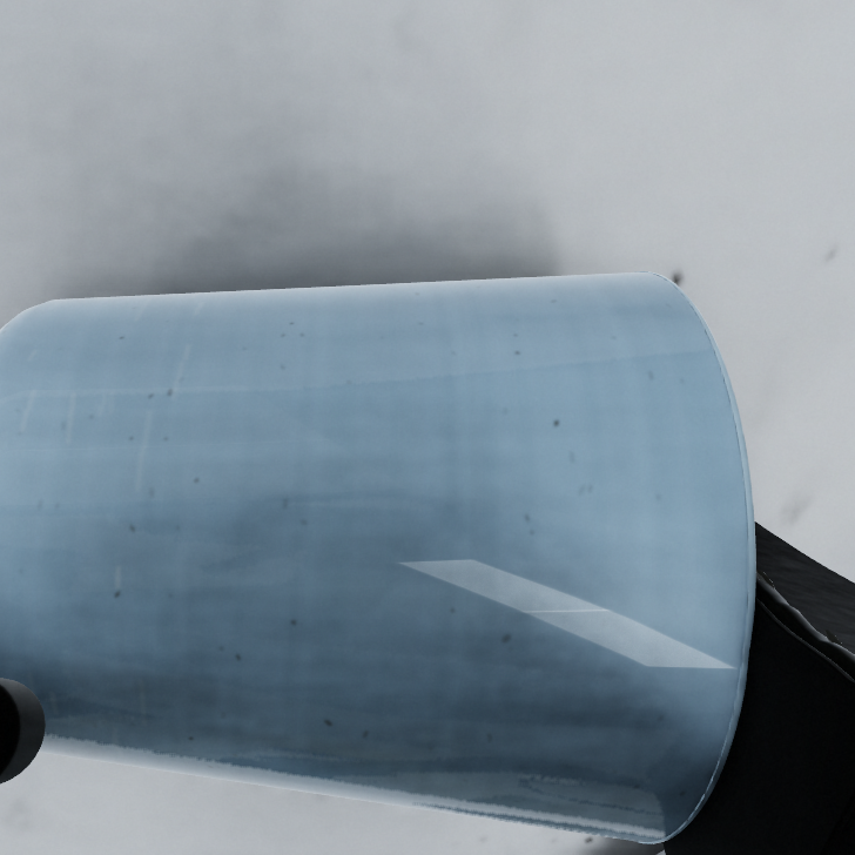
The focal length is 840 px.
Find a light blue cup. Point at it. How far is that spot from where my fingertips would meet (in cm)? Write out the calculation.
Where the fingertips would meet: at (329, 476), depth ≈ 12.5 cm
Light blue cup: at (404, 534), depth ≈ 8.2 cm
Forward = object depth − fingertip depth = 8.2 − 12.5 = -4.3 cm
Right of the fingertips ≈ 0.9 cm
Down from the fingertips ≈ 0.2 cm
Straight-line distance = √(forward² + right² + down²) = √((-4.3)² + 0.9² + 0.2²) = 4.4 cm
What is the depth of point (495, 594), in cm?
8.1
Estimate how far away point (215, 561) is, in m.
0.083
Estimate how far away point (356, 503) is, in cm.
8.3
